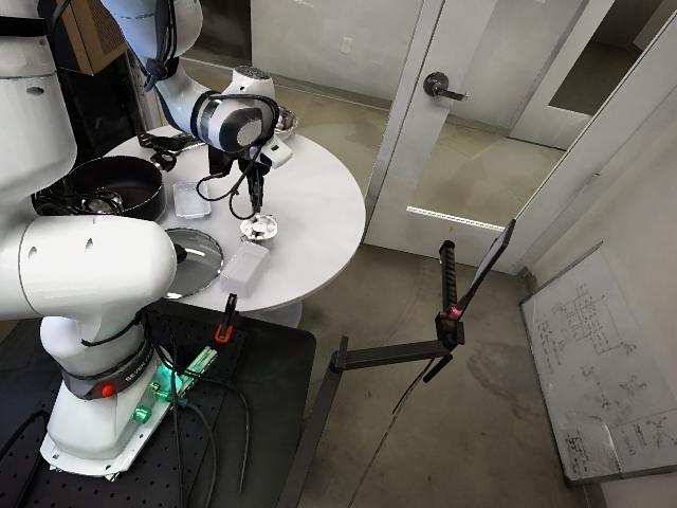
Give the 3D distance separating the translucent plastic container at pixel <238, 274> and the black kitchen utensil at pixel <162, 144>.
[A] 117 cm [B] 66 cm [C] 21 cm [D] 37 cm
[B]
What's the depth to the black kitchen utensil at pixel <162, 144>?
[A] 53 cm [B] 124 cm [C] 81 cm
[B]
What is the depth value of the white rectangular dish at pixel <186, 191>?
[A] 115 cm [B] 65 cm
[A]
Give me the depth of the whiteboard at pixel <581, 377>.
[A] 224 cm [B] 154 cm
[B]
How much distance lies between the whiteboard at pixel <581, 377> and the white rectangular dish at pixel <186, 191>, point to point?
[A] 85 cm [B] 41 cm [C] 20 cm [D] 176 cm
[D]
